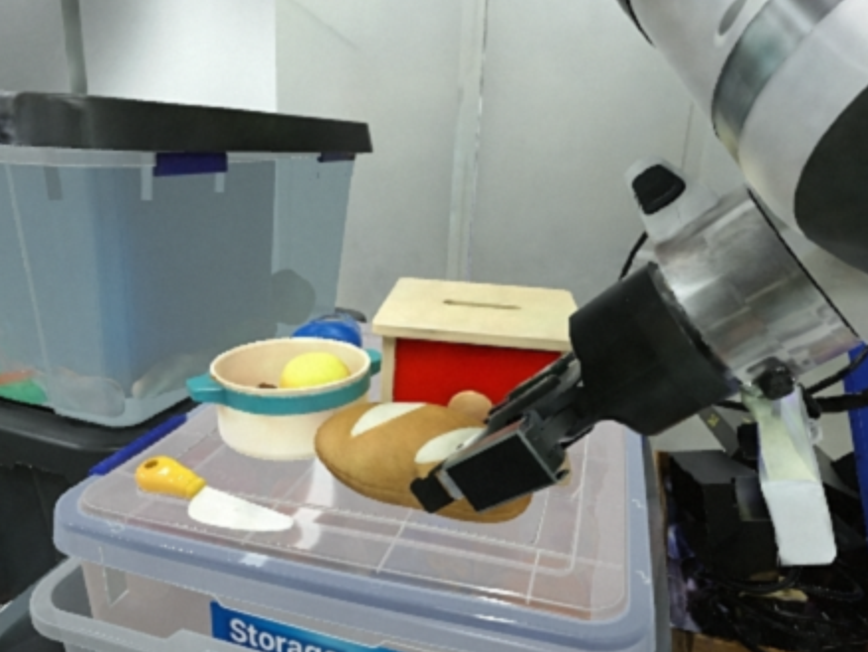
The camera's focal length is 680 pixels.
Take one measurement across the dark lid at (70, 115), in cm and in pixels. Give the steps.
Real size ≈ 4.1 cm
Edge pixels: (69, 148), (72, 93)
Size in the image = √((72 - 69)² + (148 - 93)²) = 55 px
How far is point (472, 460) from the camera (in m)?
0.331
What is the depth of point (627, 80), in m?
1.353
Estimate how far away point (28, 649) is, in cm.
45.3
